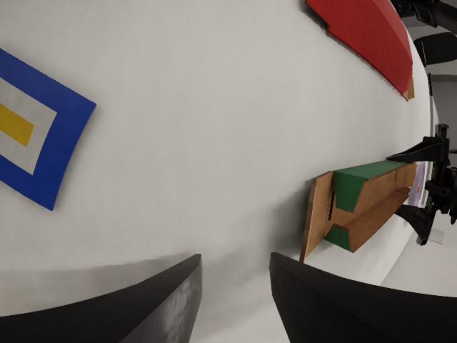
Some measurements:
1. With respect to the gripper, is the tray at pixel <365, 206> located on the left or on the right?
right
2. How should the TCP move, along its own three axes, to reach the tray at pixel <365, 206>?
right: 15.2 centimeters, then down: 2.3 centimeters, then forward: 10.3 centimeters
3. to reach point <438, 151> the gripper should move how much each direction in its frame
right: 24.7 centimeters, then up: 4.8 centimeters, then forward: 7.3 centimeters
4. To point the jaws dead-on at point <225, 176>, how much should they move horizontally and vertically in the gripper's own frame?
left: 0.5 centimeters, then up: 3.1 centimeters
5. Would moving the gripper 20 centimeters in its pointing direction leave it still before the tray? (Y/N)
N
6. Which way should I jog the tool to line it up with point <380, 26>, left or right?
right
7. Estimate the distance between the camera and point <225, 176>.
9.5 centimeters
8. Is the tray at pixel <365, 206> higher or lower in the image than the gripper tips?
higher
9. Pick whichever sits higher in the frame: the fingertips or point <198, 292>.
the fingertips
